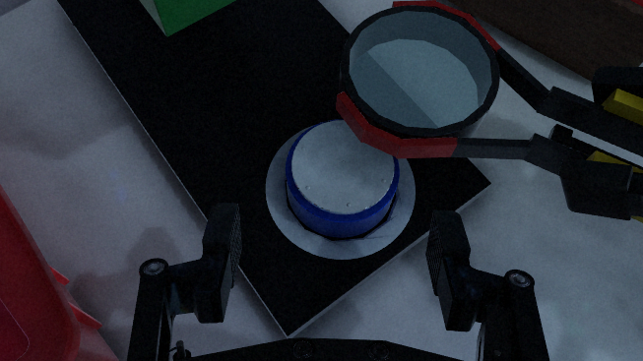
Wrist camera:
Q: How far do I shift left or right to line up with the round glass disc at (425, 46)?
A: With respect to the gripper tips, the lateral displacement of the round glass disc at (425, 46) is 31 mm to the right.
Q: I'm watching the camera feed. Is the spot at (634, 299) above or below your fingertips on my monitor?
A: In the shot, the spot at (634, 299) is below the fingertips.
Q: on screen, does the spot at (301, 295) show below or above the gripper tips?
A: The spot at (301, 295) appears below the gripper tips in the picture.
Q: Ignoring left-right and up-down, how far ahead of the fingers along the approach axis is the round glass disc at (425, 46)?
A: In the gripper's forward direction, the gap from the tips to the round glass disc at (425, 46) measures 52 mm.
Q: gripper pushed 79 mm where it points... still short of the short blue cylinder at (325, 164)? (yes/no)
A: no
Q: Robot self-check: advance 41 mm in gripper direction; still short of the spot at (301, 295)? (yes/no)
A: no
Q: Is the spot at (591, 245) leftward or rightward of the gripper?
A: In this image, the spot at (591, 245) sits on the gripper's right.
